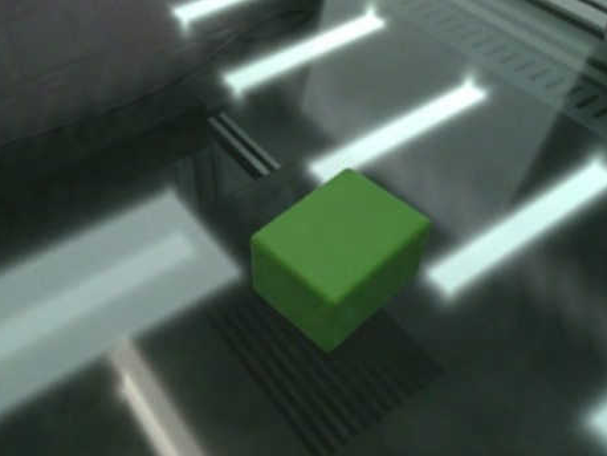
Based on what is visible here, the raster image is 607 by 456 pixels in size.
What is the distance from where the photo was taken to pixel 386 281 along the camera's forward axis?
243 mm

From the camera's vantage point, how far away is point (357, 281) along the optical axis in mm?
224

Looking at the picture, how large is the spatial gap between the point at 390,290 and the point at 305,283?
4.6cm

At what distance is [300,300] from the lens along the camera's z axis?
23.3 centimetres

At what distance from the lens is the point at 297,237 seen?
0.773ft

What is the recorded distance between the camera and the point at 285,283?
234 millimetres

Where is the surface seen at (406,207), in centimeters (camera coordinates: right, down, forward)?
(4.0, -0.8, 24.8)

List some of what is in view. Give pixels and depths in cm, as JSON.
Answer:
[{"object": "green box", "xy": [334, 261], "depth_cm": 22.9}]

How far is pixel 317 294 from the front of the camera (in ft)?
0.72

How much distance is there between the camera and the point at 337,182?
25.6 cm

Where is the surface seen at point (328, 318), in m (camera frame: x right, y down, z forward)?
(0.008, 0.033, 0.225)

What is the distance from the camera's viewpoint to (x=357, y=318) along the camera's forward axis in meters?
0.24
